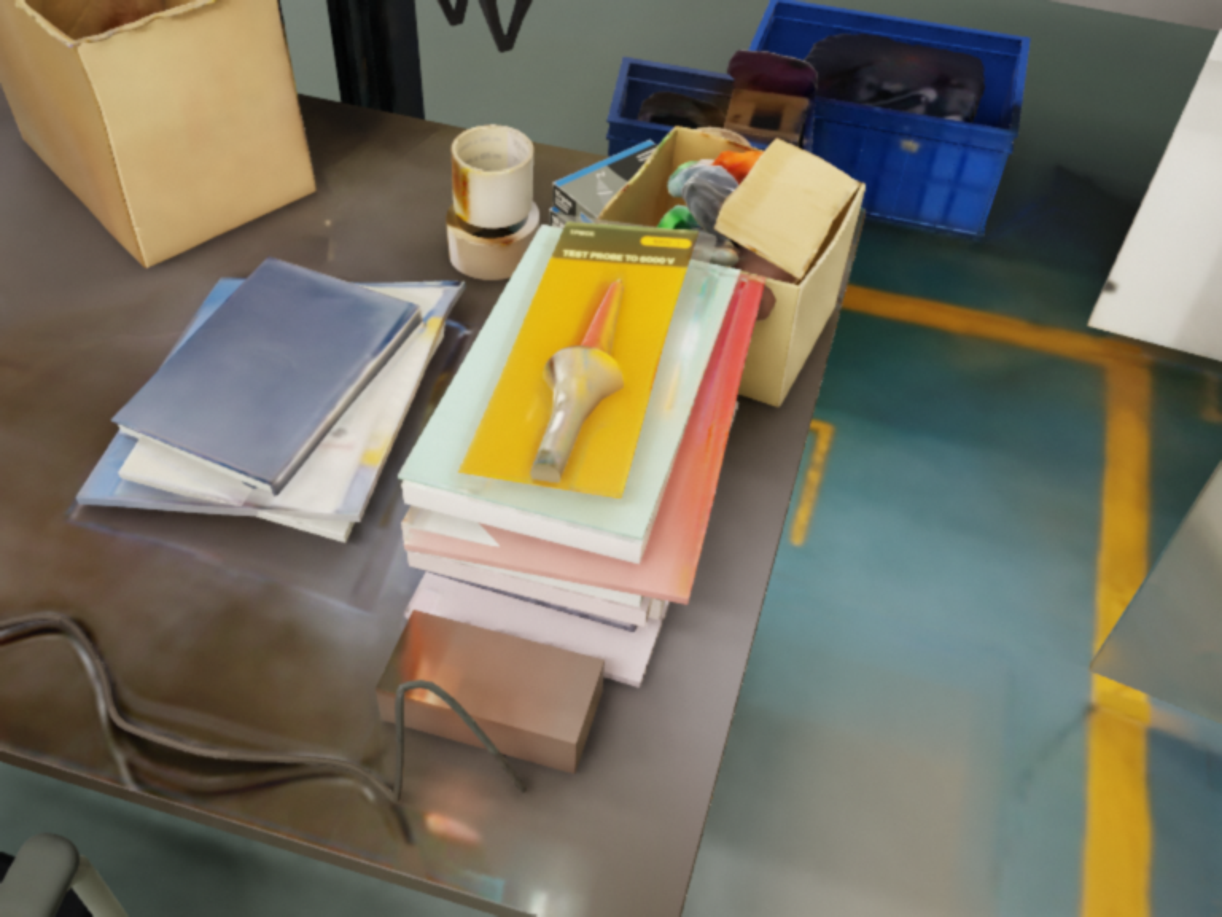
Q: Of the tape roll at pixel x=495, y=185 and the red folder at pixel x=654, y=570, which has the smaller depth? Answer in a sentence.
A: Of the tape roll at pixel x=495, y=185 and the red folder at pixel x=654, y=570, the shallower in depth is the red folder.
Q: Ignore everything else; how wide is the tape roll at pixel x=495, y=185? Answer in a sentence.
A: For the tape roll at pixel x=495, y=185, the width is 84 mm.
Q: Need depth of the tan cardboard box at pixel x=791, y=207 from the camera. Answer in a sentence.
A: The estimated depth of the tan cardboard box at pixel x=791, y=207 from the camera is 1097 mm.
